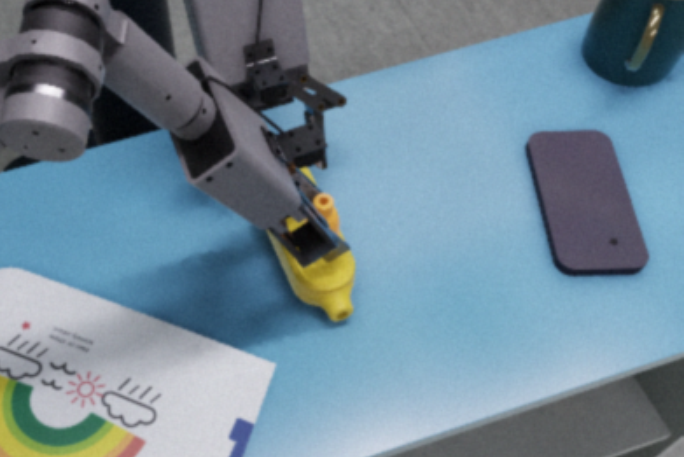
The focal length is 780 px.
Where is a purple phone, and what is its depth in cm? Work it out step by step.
Position in the image: (599, 207)
Endpoints: (540, 214), (627, 192)
Size in pixels = √((627 − 540)² + (214 − 192)²) = 90 px
Physical size ≈ 8.7 cm
Distance = focal length × physical size ÷ size in pixels = 780 × 8.7 ÷ 90 = 75.4 cm
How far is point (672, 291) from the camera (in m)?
0.704
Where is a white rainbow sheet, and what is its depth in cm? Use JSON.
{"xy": [100, 400], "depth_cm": 66.2}
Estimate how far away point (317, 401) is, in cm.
66.4
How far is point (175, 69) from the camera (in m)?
0.489
